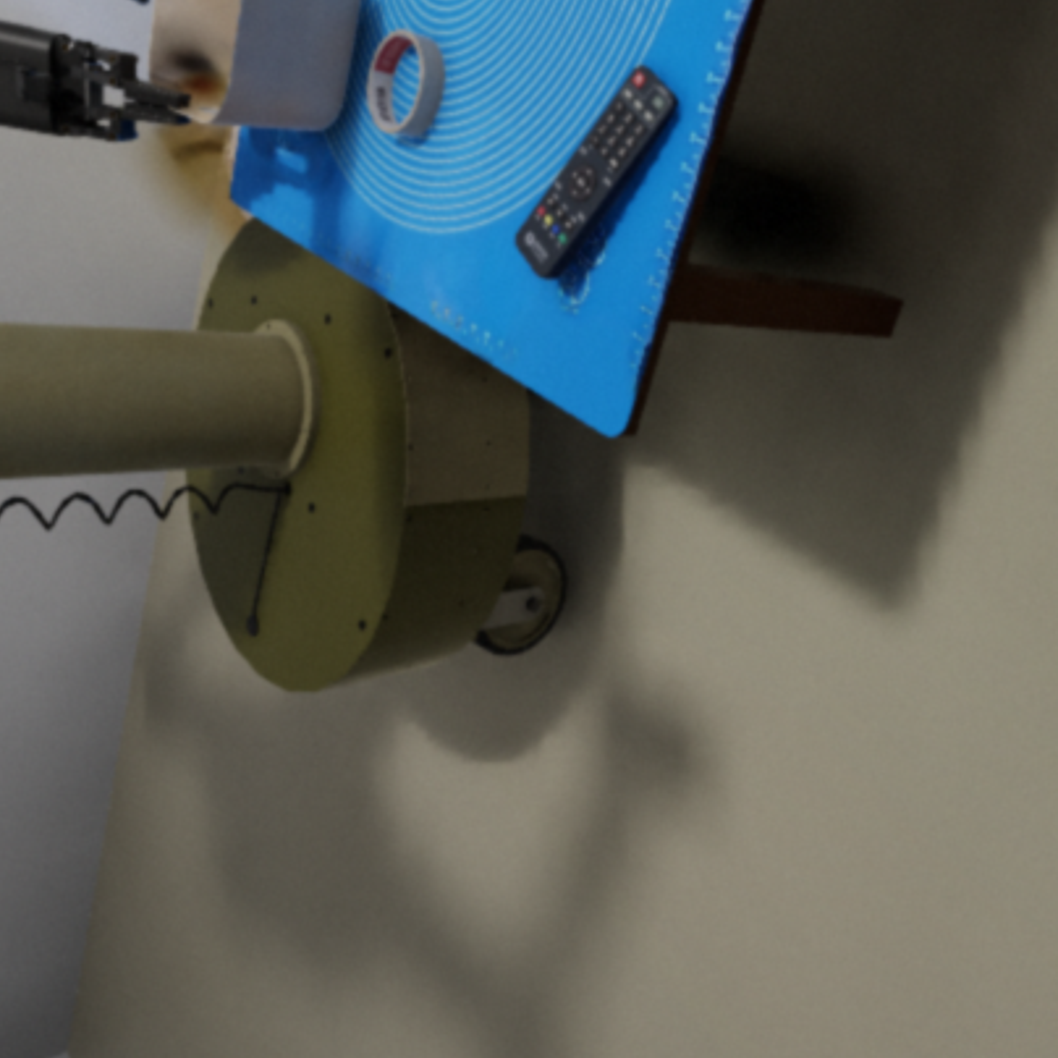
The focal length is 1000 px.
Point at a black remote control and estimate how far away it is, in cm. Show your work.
Location: (580, 200)
Endpoints: (531, 266), (662, 83)
Span in the image = √((662 - 531)² + (266 - 83)²) = 225 px
True span ≈ 15.3 cm
Distance = focal length · true span / span in the image = 1000 · 15.3 / 225 = 68.0 cm
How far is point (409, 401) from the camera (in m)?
1.020
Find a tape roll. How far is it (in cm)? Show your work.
Location: (391, 61)
Endpoints: (393, 133), (418, 34)
Span in the image = √((418 - 393)² + (133 - 34)²) = 102 px
True span ≈ 8.2 cm
Distance = focal length · true span / span in the image = 1000 · 8.2 / 102 = 80.4 cm
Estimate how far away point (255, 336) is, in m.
1.156
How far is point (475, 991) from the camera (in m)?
1.535
